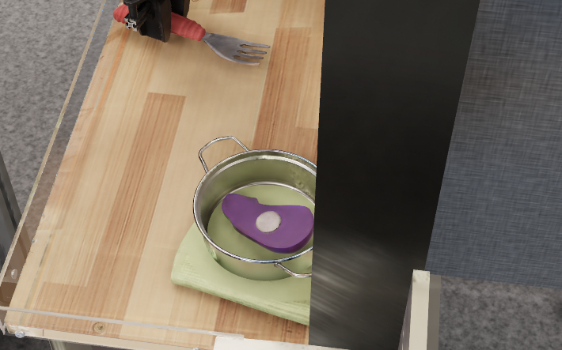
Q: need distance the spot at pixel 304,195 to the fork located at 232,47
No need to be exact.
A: 16 cm
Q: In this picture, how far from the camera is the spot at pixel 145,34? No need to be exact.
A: 77 cm
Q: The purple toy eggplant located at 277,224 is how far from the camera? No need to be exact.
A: 63 cm
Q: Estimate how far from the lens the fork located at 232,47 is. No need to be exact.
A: 77 cm
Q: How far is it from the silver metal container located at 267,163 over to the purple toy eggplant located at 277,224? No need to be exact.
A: 5 cm
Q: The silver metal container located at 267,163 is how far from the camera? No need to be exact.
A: 66 cm
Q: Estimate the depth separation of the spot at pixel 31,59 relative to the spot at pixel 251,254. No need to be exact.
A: 88 cm
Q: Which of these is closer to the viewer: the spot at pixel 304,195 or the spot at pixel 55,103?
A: The spot at pixel 304,195
